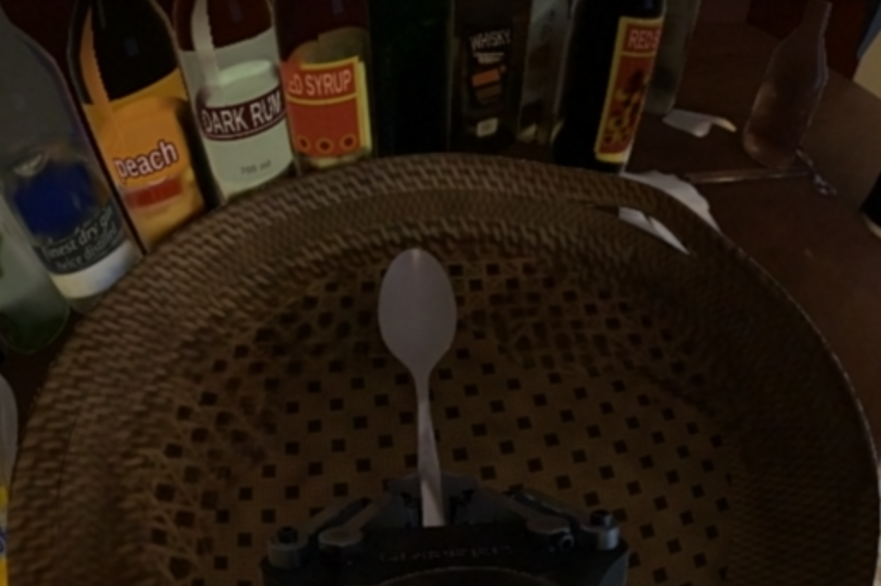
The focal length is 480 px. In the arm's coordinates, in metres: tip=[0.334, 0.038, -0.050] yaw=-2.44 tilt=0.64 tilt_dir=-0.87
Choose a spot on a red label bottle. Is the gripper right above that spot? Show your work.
Red label bottle: pixel (324, 28)
Spot straight below the gripper: (427, 494)
Offset right in the picture ≈ -0.057 m
Offset up in the picture ≈ 0.241 m
Picture right, in the arm's axes = (cos(yaw), sin(yaw)) = (cos(-2.44), sin(-2.44)) = (-0.764, -0.645)
Picture up, in the arm's axes = (-sin(yaw), cos(yaw)) = (0.645, -0.764)
Move = offset right · picture right + offset up · picture up = -0.057 · (-0.764, -0.645) + 0.241 · (0.645, -0.764) = (0.199, -0.147) m
Goal = tip + move = (0.334, 0.038) + (0.199, -0.147) = (0.533, -0.109) m
Length of the move = √(0.199² + (-0.147)²) = 0.247 m
Lined up (within 0.02 m)? 0.247 ≥ 0.02, so no
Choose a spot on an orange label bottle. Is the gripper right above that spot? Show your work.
Orange label bottle: pixel (157, 152)
Spot straight below the gripper: (427, 494)
Offset right in the picture ≈ -0.172 m
Offset up in the picture ≈ 0.184 m
Picture right, in the arm's axes = (cos(yaw), sin(yaw)) = (cos(-2.44), sin(-2.44)) = (-0.764, -0.645)
Picture up, in the arm's axes = (-sin(yaw), cos(yaw)) = (0.645, -0.764)
Move = offset right · picture right + offset up · picture up = -0.172 · (-0.764, -0.645) + 0.184 · (0.645, -0.764) = (0.250, -0.030) m
Goal = tip + move = (0.334, 0.038) + (0.250, -0.030) = (0.584, 0.008) m
Length of the move = √(0.250² + (-0.030)²) = 0.252 m
Lined up (within 0.02 m)? 0.252 ≥ 0.02, so no
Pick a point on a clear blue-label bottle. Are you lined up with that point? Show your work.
Clear blue-label bottle: pixel (50, 212)
Spot straight below the gripper: (427, 494)
Offset right in the picture ≈ -0.241 m
Offset up in the picture ≈ 0.133 m
Picture right, in the arm's axes = (cos(yaw), sin(yaw)) = (cos(-2.44), sin(-2.44)) = (-0.764, -0.645)
Picture up, in the arm's axes = (-sin(yaw), cos(yaw)) = (0.645, -0.764)
Move = offset right · picture right + offset up · picture up = -0.241 · (-0.764, -0.645) + 0.133 · (0.645, -0.764) = (0.270, 0.054) m
Goal = tip + move = (0.334, 0.038) + (0.270, 0.054) = (0.604, 0.092) m
Length of the move = √(0.270² + 0.054²) = 0.275 m
Lined up (within 0.02 m)? 0.275 ≥ 0.02, so no
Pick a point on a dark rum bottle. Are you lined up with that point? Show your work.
Dark rum bottle: pixel (245, 86)
Spot straight below the gripper: (427, 494)
Offset right in the picture ≈ -0.110 m
Offset up in the picture ≈ 0.216 m
Picture right, in the arm's axes = (cos(yaw), sin(yaw)) = (cos(-2.44), sin(-2.44)) = (-0.764, -0.645)
Picture up, in the arm's axes = (-sin(yaw), cos(yaw)) = (0.645, -0.764)
Move = offset right · picture right + offset up · picture up = -0.110 · (-0.764, -0.645) + 0.216 · (0.645, -0.764) = (0.223, -0.094) m
Goal = tip + move = (0.334, 0.038) + (0.223, -0.094) = (0.557, -0.056) m
Length of the move = √(0.223² + (-0.094)²) = 0.242 m
Lined up (within 0.02 m)? 0.242 ≥ 0.02, so no
